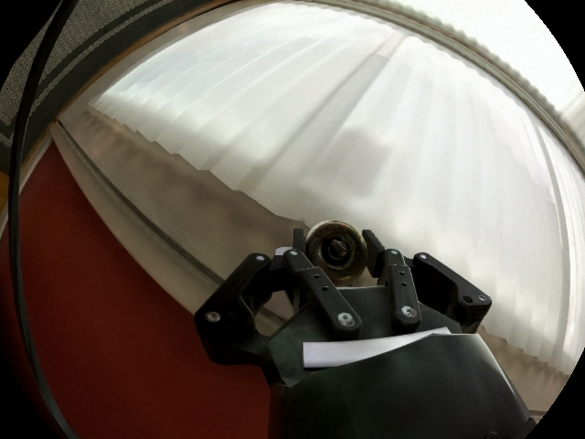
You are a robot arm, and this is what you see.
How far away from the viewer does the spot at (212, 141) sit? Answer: 237 mm
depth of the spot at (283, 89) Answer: 284 mm
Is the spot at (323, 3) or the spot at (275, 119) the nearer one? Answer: the spot at (275, 119)
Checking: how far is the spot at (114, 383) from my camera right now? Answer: 163 mm
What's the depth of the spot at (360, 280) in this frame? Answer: 195 mm
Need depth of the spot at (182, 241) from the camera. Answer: 208 mm
